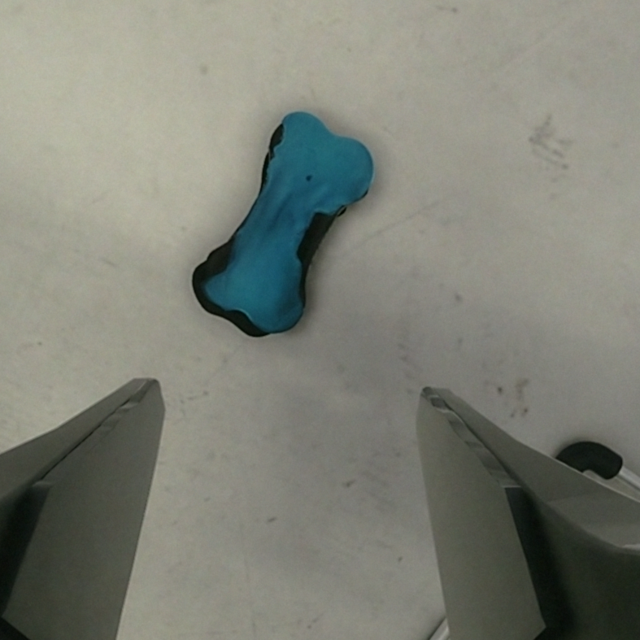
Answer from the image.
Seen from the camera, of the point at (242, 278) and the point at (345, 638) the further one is the point at (345, 638).
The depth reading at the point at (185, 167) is 241 mm.
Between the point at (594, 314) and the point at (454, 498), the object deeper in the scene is the point at (594, 314).
